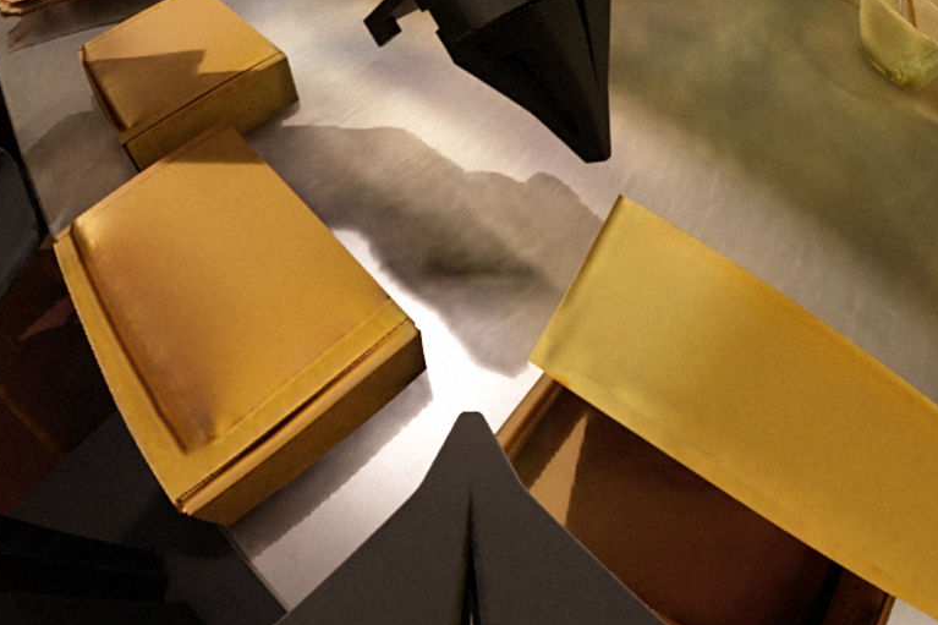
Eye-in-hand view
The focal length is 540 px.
the closed cardboard box at pixel (209,278) sideways distance from gripper = Left 11.9 cm.
jaw alignment to the surface at (712,582) = Right 10.8 cm, down 12.4 cm.
forward end effector travel left to the closed cardboard box at pixel (209,278) = 12.0 cm.
fingertip-to-surface at (385,409) distance = 13.9 cm.
the surface at (401,343) lateral position vs fingertips = Left 2.7 cm.
depth at the surface at (712,582) = 18.3 cm.
lens-to-surface at (401,343) distance = 21.4 cm.
